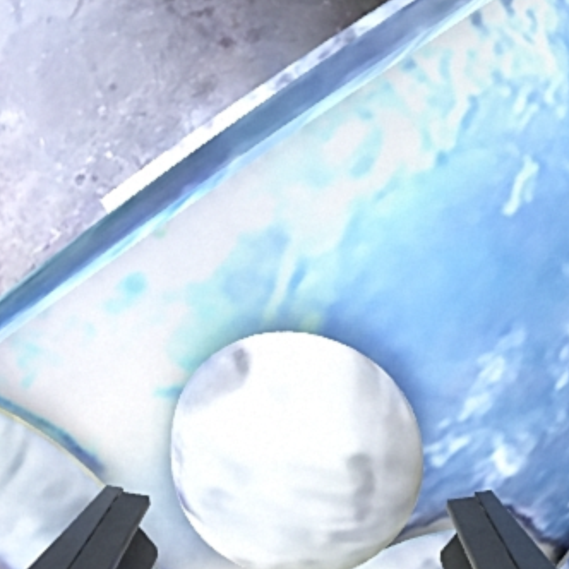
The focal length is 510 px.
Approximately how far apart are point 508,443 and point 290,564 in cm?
8.3

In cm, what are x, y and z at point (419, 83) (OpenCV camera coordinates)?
(4.2, -6.2, 14.5)

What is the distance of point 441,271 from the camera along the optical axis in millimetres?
154

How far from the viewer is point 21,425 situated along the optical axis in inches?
6.31

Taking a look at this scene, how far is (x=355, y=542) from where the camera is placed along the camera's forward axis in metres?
0.149

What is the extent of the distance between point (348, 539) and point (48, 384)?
0.112 metres

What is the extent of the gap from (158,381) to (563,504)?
15.7 centimetres

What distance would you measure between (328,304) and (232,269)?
0.031 m

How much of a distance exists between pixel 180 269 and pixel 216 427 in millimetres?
50

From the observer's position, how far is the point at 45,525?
0.147m

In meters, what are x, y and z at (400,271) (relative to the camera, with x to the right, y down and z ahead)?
(0.035, -0.003, 0.154)

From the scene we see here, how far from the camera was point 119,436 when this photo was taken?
0.169 m

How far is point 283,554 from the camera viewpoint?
0.149 meters

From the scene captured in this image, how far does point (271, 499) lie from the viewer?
14.4 centimetres

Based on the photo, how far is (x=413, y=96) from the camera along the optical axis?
0.478 ft

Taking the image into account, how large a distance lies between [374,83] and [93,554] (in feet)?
0.490

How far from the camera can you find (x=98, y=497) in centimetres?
11.9

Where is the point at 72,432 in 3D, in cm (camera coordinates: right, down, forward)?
(-7.5, 5.7, 17.0)
